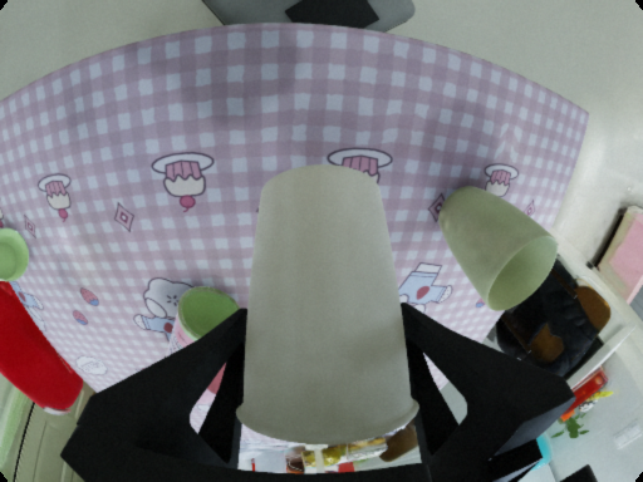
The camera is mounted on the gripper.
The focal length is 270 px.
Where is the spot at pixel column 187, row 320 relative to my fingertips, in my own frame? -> 12.4 cm to the left, then 8.8 cm down, then 8.7 cm forward
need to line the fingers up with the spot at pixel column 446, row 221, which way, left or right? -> right
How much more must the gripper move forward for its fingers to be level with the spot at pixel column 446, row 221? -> 13.2 cm
